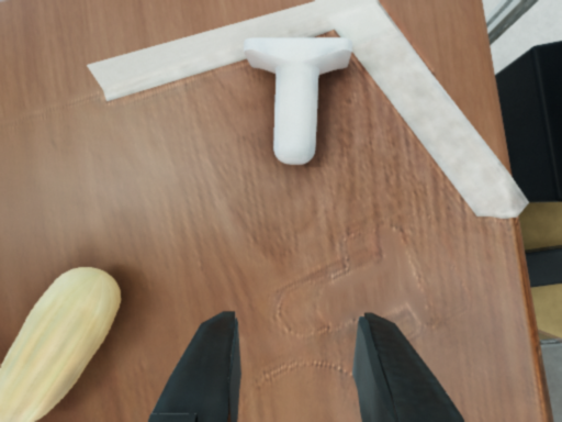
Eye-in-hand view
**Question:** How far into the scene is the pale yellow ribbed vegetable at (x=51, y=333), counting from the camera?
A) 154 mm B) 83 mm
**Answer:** A

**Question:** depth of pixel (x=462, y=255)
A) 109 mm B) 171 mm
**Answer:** B

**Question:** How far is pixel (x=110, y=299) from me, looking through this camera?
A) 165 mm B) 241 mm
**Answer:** A

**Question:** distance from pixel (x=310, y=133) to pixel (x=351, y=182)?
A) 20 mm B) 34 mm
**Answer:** B

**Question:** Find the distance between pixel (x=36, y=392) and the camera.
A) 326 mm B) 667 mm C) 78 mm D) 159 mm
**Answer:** D

